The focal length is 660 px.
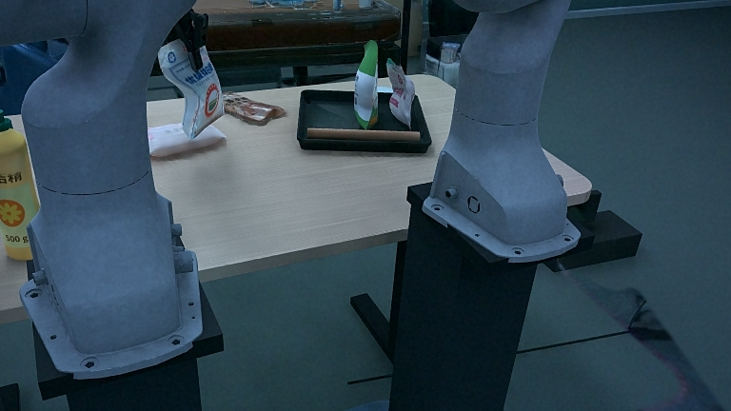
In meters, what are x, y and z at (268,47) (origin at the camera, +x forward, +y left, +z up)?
(2.142, 0.314, 0.516)

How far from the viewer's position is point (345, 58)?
232.0cm

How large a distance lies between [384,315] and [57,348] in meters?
1.473

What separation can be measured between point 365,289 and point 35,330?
5.054 feet

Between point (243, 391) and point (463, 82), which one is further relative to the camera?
point (243, 391)

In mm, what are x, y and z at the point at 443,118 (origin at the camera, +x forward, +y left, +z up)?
(1574, -185, 208)

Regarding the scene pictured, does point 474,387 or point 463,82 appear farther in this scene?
point 474,387

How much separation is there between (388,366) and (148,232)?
1306mm

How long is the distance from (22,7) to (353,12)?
1.815 meters

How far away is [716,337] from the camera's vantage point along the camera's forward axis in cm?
205.0

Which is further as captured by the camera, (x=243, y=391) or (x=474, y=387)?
(x=243, y=391)

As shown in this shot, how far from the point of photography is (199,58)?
3.973 ft

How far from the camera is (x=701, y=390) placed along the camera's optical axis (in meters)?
1.849

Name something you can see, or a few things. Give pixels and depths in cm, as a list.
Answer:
- brown sauce pouch (253,108): 150.6 cm

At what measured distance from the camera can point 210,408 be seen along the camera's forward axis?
5.547 feet

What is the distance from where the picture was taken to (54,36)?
562mm

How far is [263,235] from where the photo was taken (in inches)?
43.29

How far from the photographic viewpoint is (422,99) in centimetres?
167.2
